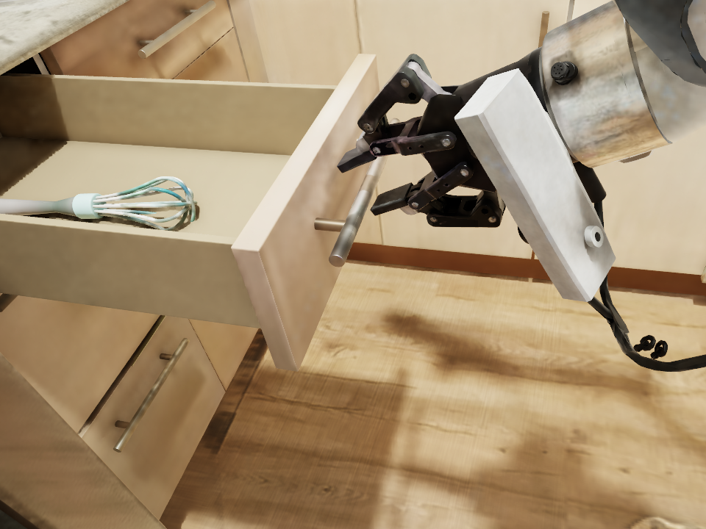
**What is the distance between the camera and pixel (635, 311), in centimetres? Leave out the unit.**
128.4

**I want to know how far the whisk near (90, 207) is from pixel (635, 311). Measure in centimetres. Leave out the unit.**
123.3

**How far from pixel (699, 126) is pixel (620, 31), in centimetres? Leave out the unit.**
6.9

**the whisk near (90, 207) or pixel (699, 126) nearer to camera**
pixel (699, 126)

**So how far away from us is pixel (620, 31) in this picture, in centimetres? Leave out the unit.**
25.9

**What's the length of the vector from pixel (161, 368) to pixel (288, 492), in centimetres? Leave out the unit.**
38.2

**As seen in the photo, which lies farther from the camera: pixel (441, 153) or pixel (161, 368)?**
pixel (161, 368)

